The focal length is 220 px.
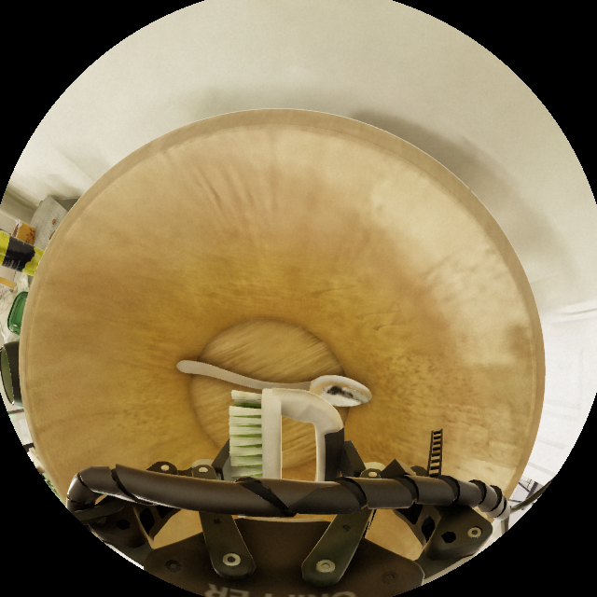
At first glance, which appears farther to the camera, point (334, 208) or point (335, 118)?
point (334, 208)

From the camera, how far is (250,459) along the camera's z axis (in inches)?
3.77

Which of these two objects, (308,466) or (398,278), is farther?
(308,466)

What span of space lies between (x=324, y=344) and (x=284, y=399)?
88 millimetres

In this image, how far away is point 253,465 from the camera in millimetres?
96

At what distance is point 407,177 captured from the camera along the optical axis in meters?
0.070

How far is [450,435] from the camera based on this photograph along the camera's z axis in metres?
0.097

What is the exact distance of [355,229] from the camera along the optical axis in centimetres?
10.8

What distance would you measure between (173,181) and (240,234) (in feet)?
0.172

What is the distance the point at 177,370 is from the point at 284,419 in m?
0.108

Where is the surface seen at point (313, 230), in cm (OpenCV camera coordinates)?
(0.9, -3.8, 11.8)

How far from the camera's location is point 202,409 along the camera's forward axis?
0.175m

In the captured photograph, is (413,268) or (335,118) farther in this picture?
(413,268)

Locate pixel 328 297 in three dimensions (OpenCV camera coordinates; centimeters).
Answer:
(2.2, -0.1, 15.4)

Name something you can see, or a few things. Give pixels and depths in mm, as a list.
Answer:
- white brush (257,429): 101 mm
- metal spoon (357,395): 168 mm

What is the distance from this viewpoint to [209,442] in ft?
0.550

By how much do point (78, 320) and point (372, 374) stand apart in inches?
8.69

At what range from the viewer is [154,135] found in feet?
0.396
